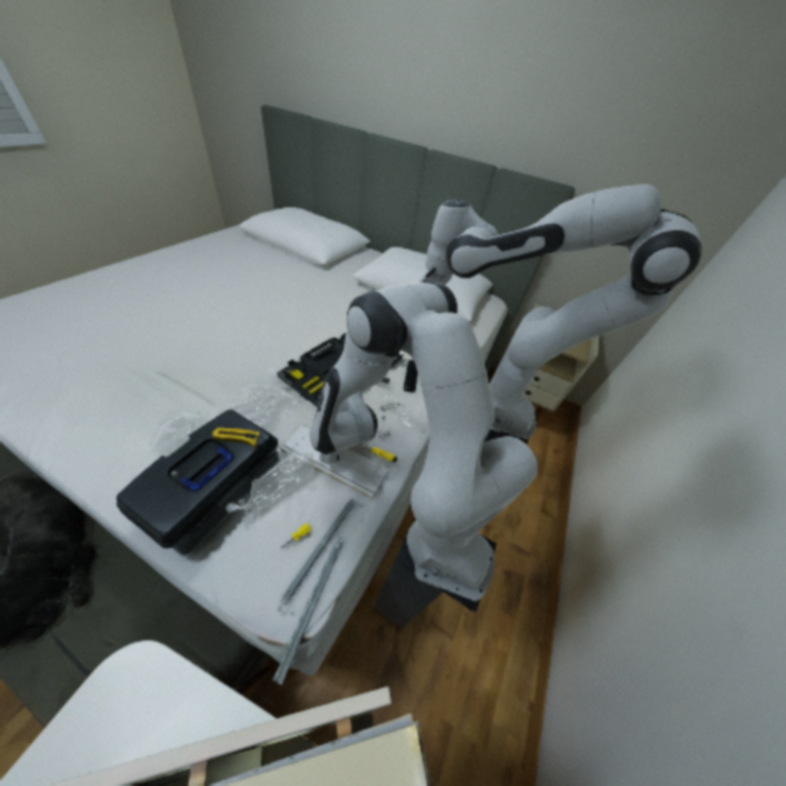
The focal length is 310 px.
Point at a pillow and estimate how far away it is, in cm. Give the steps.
Location: (321, 240)
Endpoints: (255, 216), (351, 251)
Apparent size = √((351 − 255)² + (251 − 216)²) = 102 px
Physical size ≈ 65.9 cm
Distance = focal length × physical size / apparent size = 310 × 65.9 / 102 = 200.3 cm
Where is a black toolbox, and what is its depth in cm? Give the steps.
Location: (226, 467)
Endpoints: (174, 451), (227, 505)
Apparent size = √((227 − 174)² + (505 − 451)²) = 76 px
Physical size ≈ 20.3 cm
Distance = focal length × physical size / apparent size = 310 × 20.3 / 76 = 82.8 cm
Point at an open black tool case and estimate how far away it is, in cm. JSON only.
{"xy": [310, 366], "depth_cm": 129.9}
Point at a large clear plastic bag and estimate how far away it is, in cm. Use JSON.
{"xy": [274, 484], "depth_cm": 90.0}
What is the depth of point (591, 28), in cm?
123.5
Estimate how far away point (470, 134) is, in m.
1.62
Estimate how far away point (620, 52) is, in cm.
123.6
